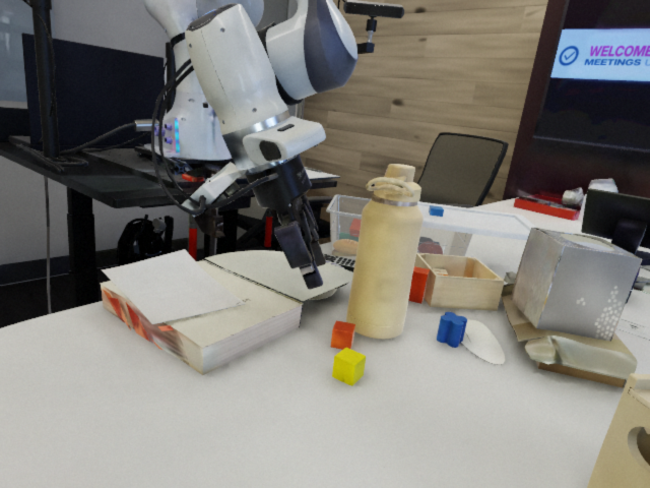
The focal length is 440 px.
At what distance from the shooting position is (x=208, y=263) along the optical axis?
2.612 feet

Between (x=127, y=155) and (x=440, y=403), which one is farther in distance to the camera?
(x=127, y=155)

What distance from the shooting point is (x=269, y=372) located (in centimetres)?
56.4

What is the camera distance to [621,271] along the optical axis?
61.7 cm

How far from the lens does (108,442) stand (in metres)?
0.43

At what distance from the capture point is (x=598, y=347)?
0.62 metres

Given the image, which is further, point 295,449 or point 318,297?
point 318,297

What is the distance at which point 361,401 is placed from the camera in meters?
0.53

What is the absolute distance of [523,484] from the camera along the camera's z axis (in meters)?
0.43

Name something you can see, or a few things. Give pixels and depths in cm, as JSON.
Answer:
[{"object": "red block", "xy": [343, 342], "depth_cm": 63.3}, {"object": "red tray", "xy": [551, 209], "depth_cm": 182.6}, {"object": "water bottle", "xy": [392, 268], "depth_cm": 64.0}, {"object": "white paper", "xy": [174, 288], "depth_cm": 67.1}, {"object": "cream open book", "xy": [241, 330], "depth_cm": 57.7}]

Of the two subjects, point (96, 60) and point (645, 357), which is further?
point (96, 60)

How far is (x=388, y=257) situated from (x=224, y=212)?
518 mm

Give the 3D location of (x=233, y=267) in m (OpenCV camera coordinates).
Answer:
(-0.162, 0.042, 0.779)

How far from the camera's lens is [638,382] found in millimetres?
370

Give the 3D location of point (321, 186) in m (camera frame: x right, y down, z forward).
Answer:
(-0.009, -0.146, 1.122)

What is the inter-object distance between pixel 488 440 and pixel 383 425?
0.380 feet

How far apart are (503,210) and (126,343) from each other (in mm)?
1605

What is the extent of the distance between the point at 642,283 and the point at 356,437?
978 mm
